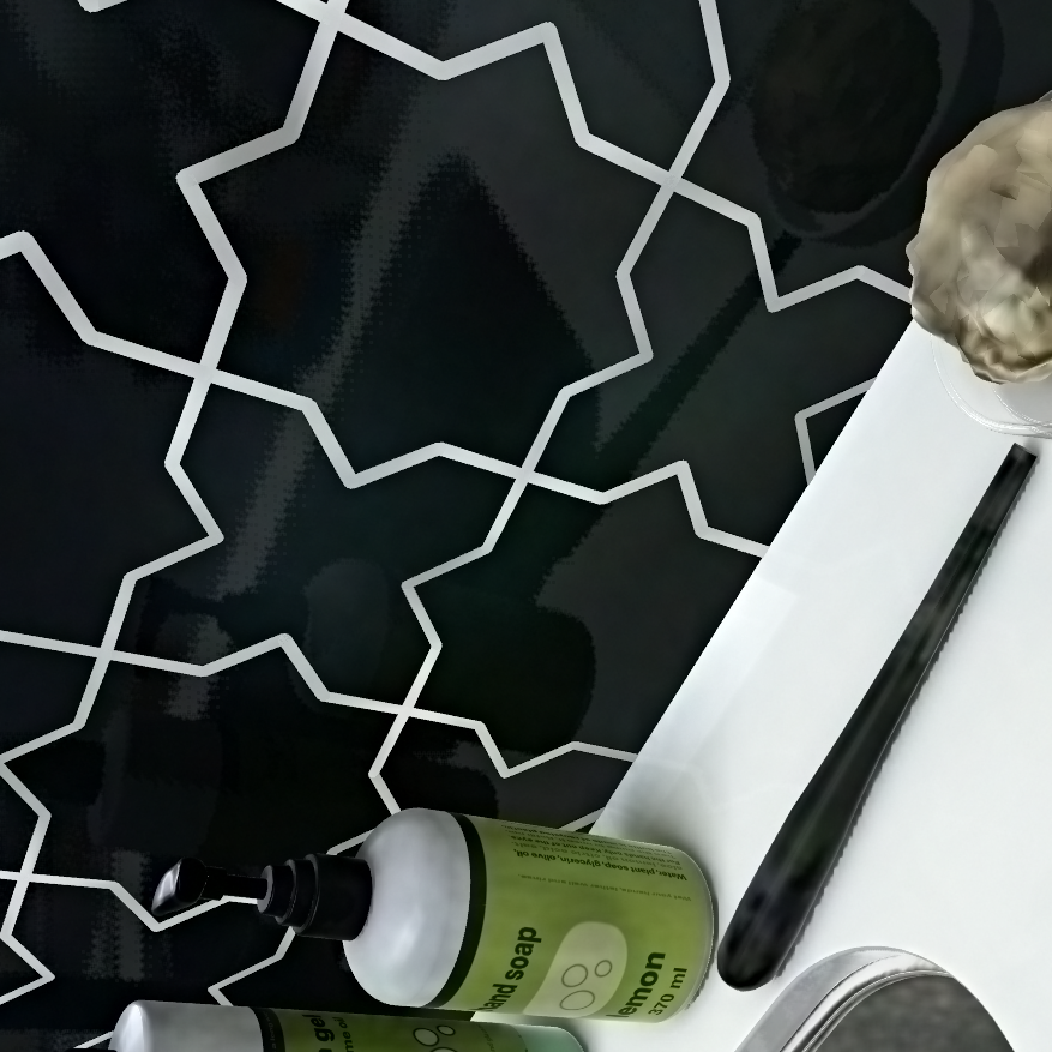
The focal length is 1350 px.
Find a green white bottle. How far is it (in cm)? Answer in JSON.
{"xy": [449, 927], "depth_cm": 43.9}
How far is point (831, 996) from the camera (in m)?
0.474
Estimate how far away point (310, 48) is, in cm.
35.5
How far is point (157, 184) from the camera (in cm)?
36.4
